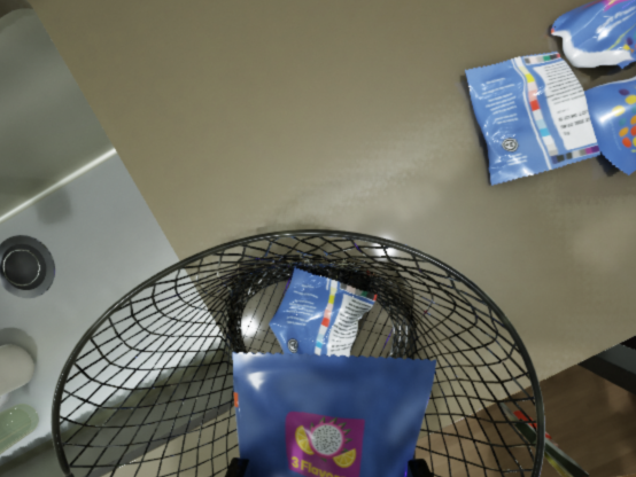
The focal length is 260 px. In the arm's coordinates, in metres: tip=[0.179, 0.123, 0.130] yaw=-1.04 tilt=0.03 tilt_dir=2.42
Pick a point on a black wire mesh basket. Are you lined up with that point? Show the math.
Black wire mesh basket: at (90, 331)
Spot straight below the gripper: (333, 351)
Error right in the picture: about -0.095 m
Error up in the picture: about 0.052 m
Picture right, in the arm's axes = (cos(yaw), sin(yaw)) = (cos(-1.04), sin(-1.04)) = (0.506, -0.862)
Picture up, in the arm's axes = (-sin(yaw), cos(yaw)) = (0.862, 0.506)
Move = error right * picture right + error up * picture up = -0.095 * (0.506, -0.862) + 0.052 * (0.862, 0.506) = (-0.003, 0.108) m
New position = tip + move = (0.179, 0.123) + (-0.003, 0.108) = (0.176, 0.231) m
Length of the move = sqrt((-0.003)^2 + 0.108^2) = 0.108 m
Lined up (within 0.02 m)? 0.108 >= 0.02, so no
